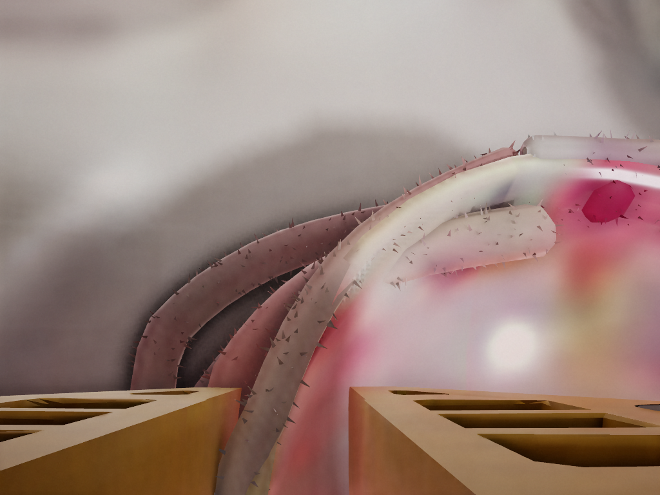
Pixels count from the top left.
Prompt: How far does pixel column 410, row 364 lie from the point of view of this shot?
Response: around 97 millimetres

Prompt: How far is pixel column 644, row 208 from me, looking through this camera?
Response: around 98 millimetres

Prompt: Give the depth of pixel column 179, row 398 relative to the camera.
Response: around 63 millimetres

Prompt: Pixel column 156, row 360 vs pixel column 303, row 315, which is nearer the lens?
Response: pixel column 303, row 315

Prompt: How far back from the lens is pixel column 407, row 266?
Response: around 88 millimetres

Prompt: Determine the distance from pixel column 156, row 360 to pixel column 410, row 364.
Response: around 34 millimetres

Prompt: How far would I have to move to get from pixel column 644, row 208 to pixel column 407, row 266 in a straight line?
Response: around 36 millimetres

